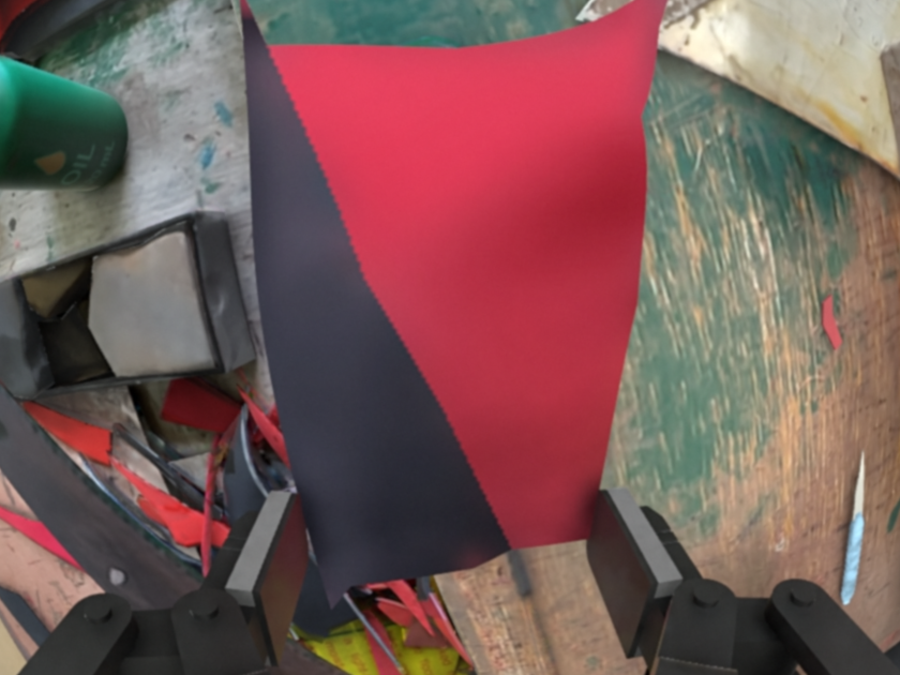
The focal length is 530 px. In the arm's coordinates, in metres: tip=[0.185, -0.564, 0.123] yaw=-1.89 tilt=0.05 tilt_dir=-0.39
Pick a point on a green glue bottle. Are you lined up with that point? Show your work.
Green glue bottle: pixel (0, 136)
Where the gripper would land: (440, 417)
Offset right in the image ~ -0.161 m
Offset up in the image ~ 0.107 m
Image right, in the arm's axes = (cos(yaw), sin(yaw)) = (cos(-1.89), sin(-1.89)) = (-0.314, -0.949)
Image up, in the arm's axes = (-sin(yaw), cos(yaw)) = (0.949, -0.314)
Move = offset right * image right + offset up * image up = -0.161 * (-0.314, -0.949) + 0.107 * (0.949, -0.314) = (0.152, 0.119) m
Target = tip + move = (0.185, -0.564) + (0.152, 0.119) = (0.337, -0.445) m
Length of the move = sqrt(0.152**2 + 0.119**2) = 0.193 m
Lined up (within 0.02 m)? 0.193 >= 0.02, so no
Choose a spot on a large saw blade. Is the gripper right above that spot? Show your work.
Large saw blade: pixel (60, 496)
Where the gripper would land: (440, 417)
Offset right in the image ~ -0.126 m
Offset up in the image ~ -0.015 m
Image right, in the arm's axes = (cos(yaw), sin(yaw)) = (cos(-1.89), sin(-1.89)) = (-0.314, -0.949)
Image up, in the arm's axes = (-sin(yaw), cos(yaw)) = (0.949, -0.314)
Move = offset right * image right + offset up * image up = -0.126 * (-0.314, -0.949) + (-0.015) * (0.949, -0.314) = (0.025, 0.124) m
Target = tip + move = (0.185, -0.564) + (0.025, 0.124) = (0.210, -0.440) m
Length of the move = sqrt(0.025**2 + 0.124**2) = 0.126 m
Lined up (within 0.02 m)? 0.126 >= 0.02, so no
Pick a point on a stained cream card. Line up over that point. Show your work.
Stained cream card: pixel (835, 32)
Where the gripper would land: (440, 417)
Offset right in the image ~ 0.168 m
Offset up in the image ~ 0.157 m
Image right, in the arm's axes = (cos(yaw), sin(yaw)) = (cos(-1.89), sin(-1.89)) = (-0.314, -0.949)
Image up, in the arm's axes = (-sin(yaw), cos(yaw)) = (0.949, -0.314)
Move = offset right * image right + offset up * image up = 0.168 * (-0.314, -0.949) + 0.157 * (0.949, -0.314) = (0.096, -0.209) m
Target = tip + move = (0.185, -0.564) + (0.096, -0.209) = (0.281, -0.773) m
Length of the move = sqrt(0.096**2 + (-0.209)**2) = 0.230 m
Lined up already (within 0.02 m)? 0.230 >= 0.02, so no
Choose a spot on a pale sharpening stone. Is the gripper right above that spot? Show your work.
Pale sharpening stone: pixel (158, 309)
Where the gripper would land: (440, 417)
Offset right in the image ~ -0.116 m
Offset up in the image ~ 0.035 m
Image right, in the arm's axes = (cos(yaw), sin(yaw)) = (cos(-1.89), sin(-1.89)) = (-0.314, -0.949)
Image up, in the arm's axes = (-sin(yaw), cos(yaw)) = (0.949, -0.314)
Move = offset right * image right + offset up * image up = -0.116 * (-0.314, -0.949) + 0.035 * (0.949, -0.314) = (0.070, 0.099) m
Target = tip + move = (0.185, -0.564) + (0.070, 0.099) = (0.255, -0.465) m
Length of the move = sqrt(0.070**2 + 0.099**2) = 0.121 m
Lined up (within 0.02 m)? 0.121 >= 0.02, so no
